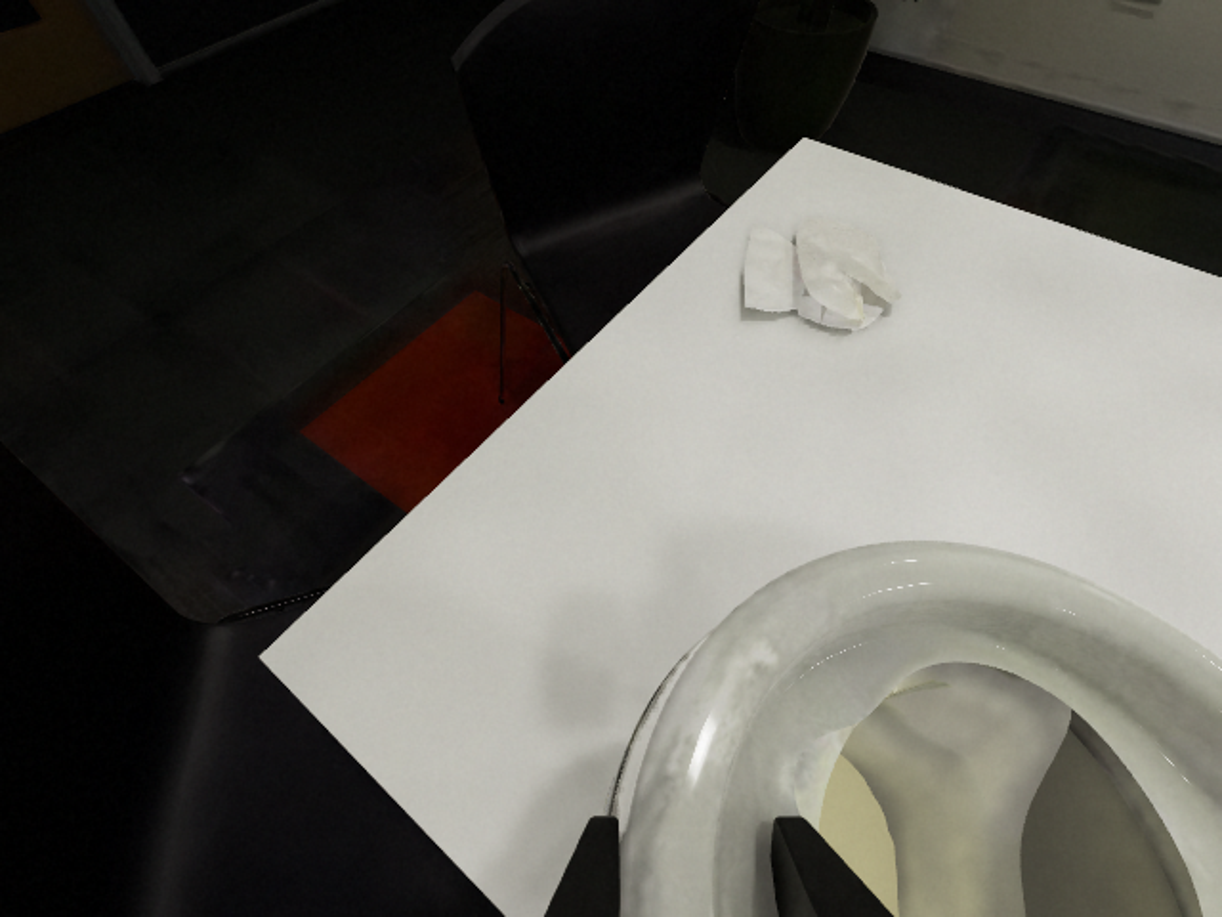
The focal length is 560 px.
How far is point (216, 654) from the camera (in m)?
0.601
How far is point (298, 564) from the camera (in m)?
1.159
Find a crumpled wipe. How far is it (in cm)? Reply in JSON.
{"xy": [850, 266], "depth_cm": 50.8}
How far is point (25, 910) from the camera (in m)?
0.414
